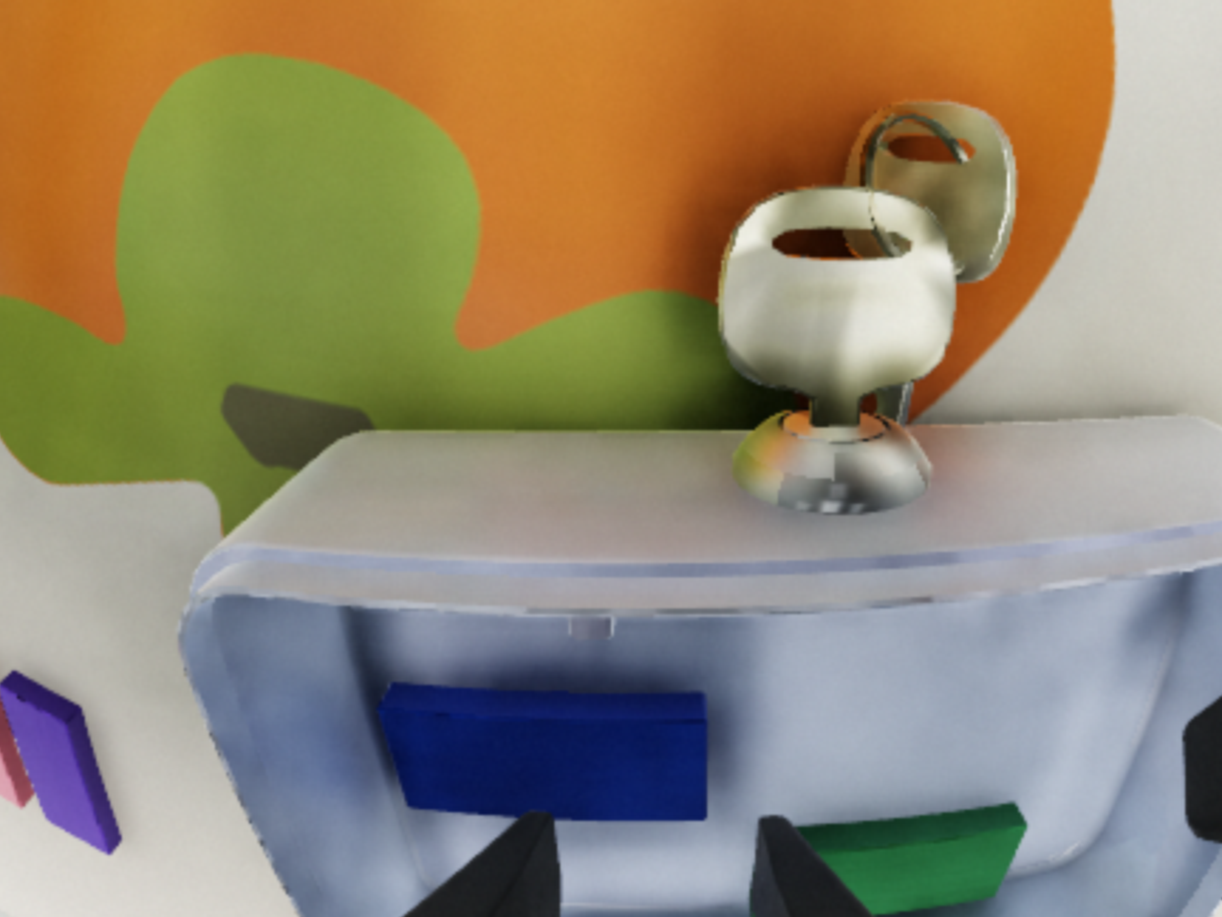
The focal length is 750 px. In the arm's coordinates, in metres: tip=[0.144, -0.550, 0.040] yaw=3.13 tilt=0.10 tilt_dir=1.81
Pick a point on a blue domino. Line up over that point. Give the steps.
Blue domino: pixel (468, 740)
Spot straight below the gripper: (656, 764)
Offset right in the picture ≈ -0.025 m
Offset up in the picture ≈ 0.003 m
Picture right, in the arm's axes = (cos(yaw), sin(yaw)) = (cos(3.13), sin(3.13)) = (-1.000, 0.012)
Picture up, in the arm's axes = (-sin(yaw), cos(yaw)) = (-0.012, -1.000)
Move = offset right × picture right + offset up × picture up = -0.025 × (-1.000, 0.012) + 0.003 × (-0.012, -1.000) = (0.025, -0.003) m
New position = tip + move = (0.144, -0.550) + (0.025, -0.003) = (0.169, -0.553) m
Distance to move = √(0.025² + (-0.003)²) = 0.025 m
Lined up already (within 0.02 m)? 0.025 ≥ 0.02, so no
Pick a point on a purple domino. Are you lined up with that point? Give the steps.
Purple domino: pixel (63, 793)
Spot straight below the gripper: (656, 764)
Offset right in the picture ≈ -0.130 m
Offset up in the picture ≈ -0.042 m
Picture right, in the arm's axes = (cos(yaw), sin(yaw)) = (cos(3.13), sin(3.13)) = (-1.000, 0.012)
Picture up, in the arm's axes = (-sin(yaw), cos(yaw)) = (-0.012, -1.000)
Move = offset right × picture right + offset up × picture up = -0.130 × (-1.000, 0.012) + (-0.042) × (-0.012, -1.000) = (0.131, 0.040) m
New position = tip + move = (0.144, -0.550) + (0.131, 0.040) = (0.275, -0.510) m
Distance to move = √(0.131² + 0.040²) = 0.137 m
Lined up (within 0.02 m)? 0.137 ≥ 0.02, so no
